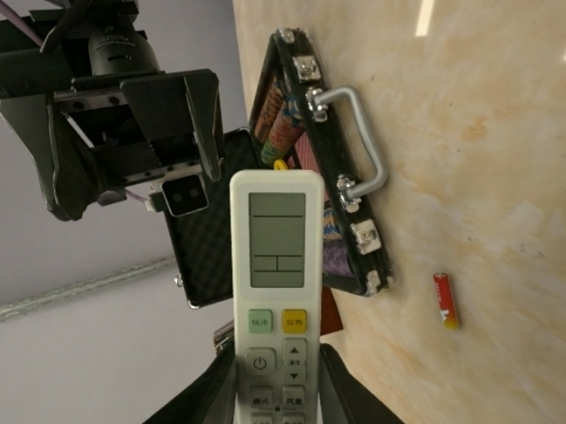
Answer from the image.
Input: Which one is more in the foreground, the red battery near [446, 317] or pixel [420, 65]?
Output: pixel [420, 65]
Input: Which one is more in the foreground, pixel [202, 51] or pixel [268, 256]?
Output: pixel [268, 256]
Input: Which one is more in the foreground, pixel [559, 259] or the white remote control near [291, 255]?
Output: the white remote control near [291, 255]
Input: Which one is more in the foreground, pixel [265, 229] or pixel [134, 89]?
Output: pixel [265, 229]
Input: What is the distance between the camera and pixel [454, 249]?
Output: around 17.3 cm
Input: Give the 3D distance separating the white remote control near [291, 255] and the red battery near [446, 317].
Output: around 16.8 cm
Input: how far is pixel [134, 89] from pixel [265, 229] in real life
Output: around 14.0 cm
